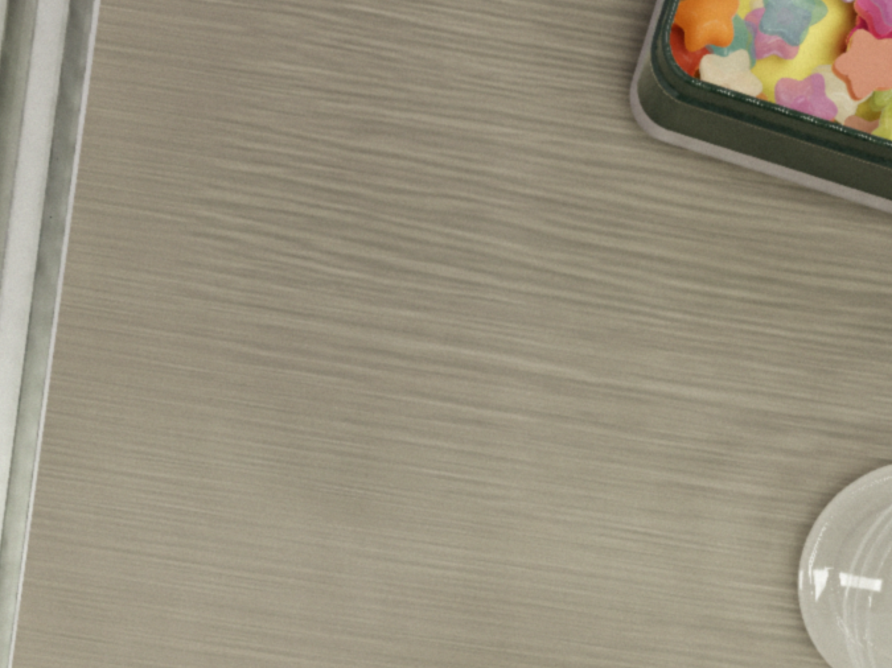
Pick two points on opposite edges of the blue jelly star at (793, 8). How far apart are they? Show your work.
Real size: about 1.9 cm
Endpoints: (764, 5), (827, 13)
Size in the image = sqrt((827 - 764)^2 + (13 - 5)^2) = 64 px
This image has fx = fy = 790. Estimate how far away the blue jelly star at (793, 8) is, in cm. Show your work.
Distance = focal length * real size / size in the image = 790 * 1.9 / 64 = 23.5 cm
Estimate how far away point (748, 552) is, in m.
0.27
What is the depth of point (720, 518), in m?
0.27
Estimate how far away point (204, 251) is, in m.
0.26
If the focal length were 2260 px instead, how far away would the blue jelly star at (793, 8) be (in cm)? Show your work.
Distance = focal length * real size / size in the image = 2260 * 1.9 / 64 = 67.1 cm
